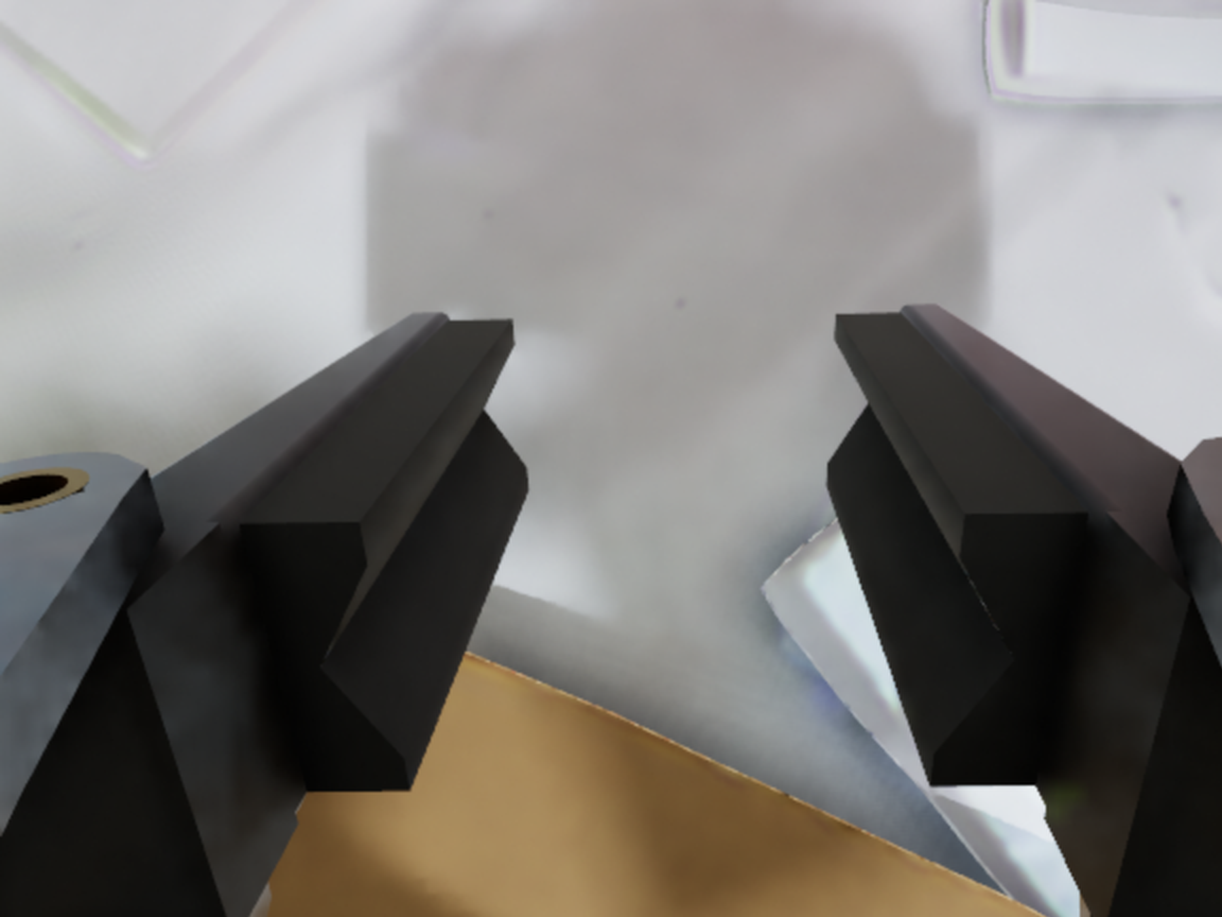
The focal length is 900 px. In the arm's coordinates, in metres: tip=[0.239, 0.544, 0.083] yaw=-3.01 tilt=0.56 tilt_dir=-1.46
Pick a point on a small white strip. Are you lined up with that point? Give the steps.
Small white strip: at (1210, 68)
Spot straight below the gripper: (678, 483)
Offset right in the picture ≈ 0.104 m
Offset up in the picture ≈ 0.079 m
Picture right, in the arm's axes = (cos(yaw), sin(yaw)) = (cos(-3.01), sin(-3.01)) = (-0.991, -0.131)
Picture up, in the arm's axes = (-sin(yaw), cos(yaw)) = (0.131, -0.991)
Move = offset right * picture right + offset up * picture up = 0.104 * (-0.991, -0.131) + 0.079 * (0.131, -0.991) = (-0.093, -0.092) m
Goal = tip + move = (0.239, 0.544) + (-0.093, -0.092) = (0.146, 0.452) m
Distance to move = sqrt((-0.093)^2 + (-0.092)^2) = 0.131 m
Lined up (within 0.02 m)? 0.131 >= 0.02, so no
